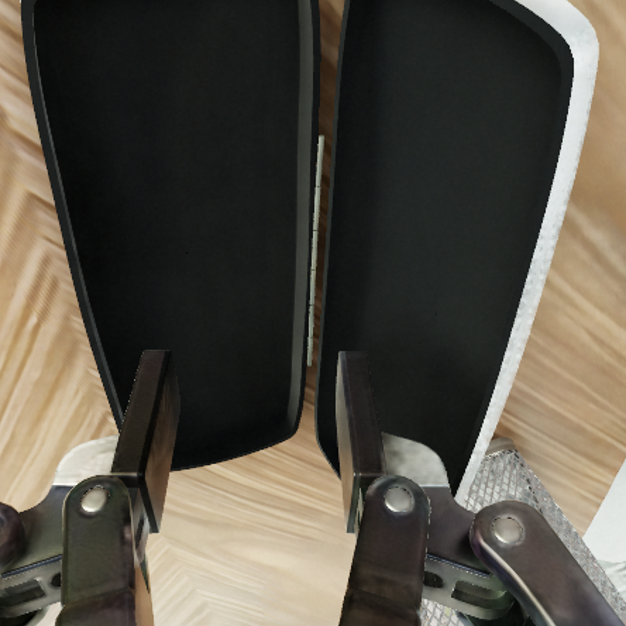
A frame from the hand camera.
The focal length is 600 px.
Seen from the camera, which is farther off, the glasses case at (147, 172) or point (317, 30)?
glasses case at (147, 172)
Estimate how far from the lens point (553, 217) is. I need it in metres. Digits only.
0.102
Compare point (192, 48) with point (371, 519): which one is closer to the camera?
point (371, 519)
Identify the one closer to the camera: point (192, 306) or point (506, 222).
point (506, 222)
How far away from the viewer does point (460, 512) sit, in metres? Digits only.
0.116
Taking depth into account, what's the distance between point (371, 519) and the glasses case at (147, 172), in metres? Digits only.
0.100
